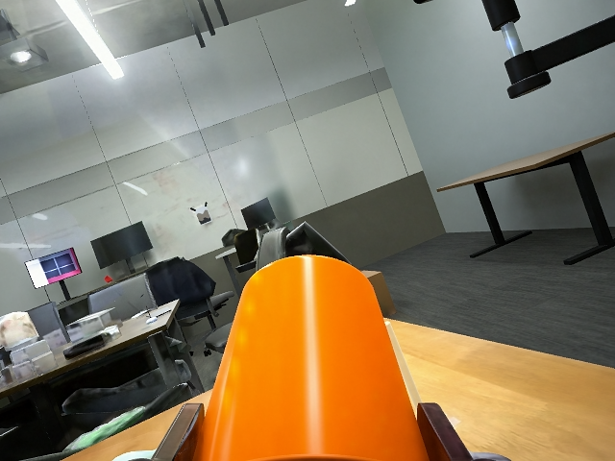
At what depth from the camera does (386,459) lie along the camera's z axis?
0.121 metres

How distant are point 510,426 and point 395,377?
264 mm

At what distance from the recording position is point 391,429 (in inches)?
5.14

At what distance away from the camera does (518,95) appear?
56.9 cm

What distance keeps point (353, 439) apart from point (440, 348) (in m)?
0.474

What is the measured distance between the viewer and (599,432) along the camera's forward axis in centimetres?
31.7

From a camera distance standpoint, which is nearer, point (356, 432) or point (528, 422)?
point (356, 432)

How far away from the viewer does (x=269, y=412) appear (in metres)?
0.129

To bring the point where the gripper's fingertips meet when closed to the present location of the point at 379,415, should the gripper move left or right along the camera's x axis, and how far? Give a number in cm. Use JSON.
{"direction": "right", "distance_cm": 1.9}

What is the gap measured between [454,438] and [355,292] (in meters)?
0.058

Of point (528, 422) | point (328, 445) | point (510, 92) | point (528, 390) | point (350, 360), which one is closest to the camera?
point (328, 445)

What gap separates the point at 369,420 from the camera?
0.129 metres

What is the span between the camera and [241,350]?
0.155 metres

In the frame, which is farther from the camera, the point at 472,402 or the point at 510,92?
the point at 510,92

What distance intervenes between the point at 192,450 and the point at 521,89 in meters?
0.557

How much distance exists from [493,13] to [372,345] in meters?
0.542

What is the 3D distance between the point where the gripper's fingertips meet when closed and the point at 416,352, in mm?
436

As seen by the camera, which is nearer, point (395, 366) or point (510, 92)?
point (395, 366)

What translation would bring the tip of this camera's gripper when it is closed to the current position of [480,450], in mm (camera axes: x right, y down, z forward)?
(125, 93, 175)

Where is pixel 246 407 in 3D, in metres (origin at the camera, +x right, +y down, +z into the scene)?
(-0.017, 0.050, 0.133)

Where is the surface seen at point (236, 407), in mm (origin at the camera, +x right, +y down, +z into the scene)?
(-20, 51, 135)

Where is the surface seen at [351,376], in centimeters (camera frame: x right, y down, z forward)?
(1.3, 4.3, 13.9)

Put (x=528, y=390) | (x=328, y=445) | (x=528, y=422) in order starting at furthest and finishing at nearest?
(x=528, y=390), (x=528, y=422), (x=328, y=445)

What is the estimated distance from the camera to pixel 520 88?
0.560m

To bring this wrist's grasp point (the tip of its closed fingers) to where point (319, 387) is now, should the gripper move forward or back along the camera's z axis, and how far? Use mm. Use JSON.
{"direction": "back", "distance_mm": 37}

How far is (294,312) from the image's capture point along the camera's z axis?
0.158 metres
